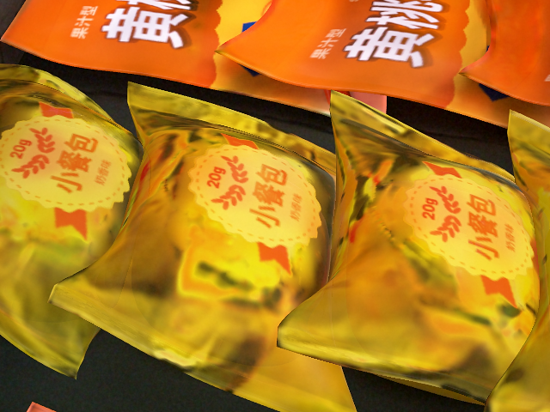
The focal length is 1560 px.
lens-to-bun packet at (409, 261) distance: 388 millimetres
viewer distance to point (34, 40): 514 millimetres
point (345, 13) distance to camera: 531 millimetres
